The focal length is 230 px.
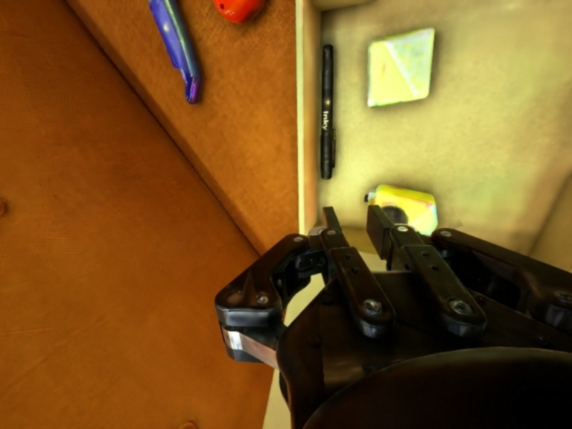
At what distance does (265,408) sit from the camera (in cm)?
33.4

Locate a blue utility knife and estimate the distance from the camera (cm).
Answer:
(176, 24), 28.0 cm

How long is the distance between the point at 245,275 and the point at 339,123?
0.738 feet

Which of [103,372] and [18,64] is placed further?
[18,64]

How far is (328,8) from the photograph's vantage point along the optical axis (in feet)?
0.726

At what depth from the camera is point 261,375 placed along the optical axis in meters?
0.343

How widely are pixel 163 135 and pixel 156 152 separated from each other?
0.133 ft

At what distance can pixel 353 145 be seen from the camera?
0.267 metres

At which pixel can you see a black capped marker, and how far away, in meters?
(329, 147), 0.266 meters

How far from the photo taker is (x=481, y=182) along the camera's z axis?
0.231 meters

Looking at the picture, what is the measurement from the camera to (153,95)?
37.5 centimetres

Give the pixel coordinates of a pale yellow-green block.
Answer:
[386, 68]

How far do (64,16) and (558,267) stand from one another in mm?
687

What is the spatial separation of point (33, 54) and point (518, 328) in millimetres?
524

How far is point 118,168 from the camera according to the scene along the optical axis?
321 mm

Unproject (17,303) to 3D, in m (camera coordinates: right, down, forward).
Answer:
(-0.286, 0.095, 0.248)

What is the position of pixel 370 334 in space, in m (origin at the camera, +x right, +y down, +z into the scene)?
(0.024, 0.034, 0.067)

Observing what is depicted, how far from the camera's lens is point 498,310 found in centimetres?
7.4

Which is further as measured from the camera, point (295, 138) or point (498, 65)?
point (295, 138)

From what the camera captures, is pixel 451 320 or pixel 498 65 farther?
pixel 498 65
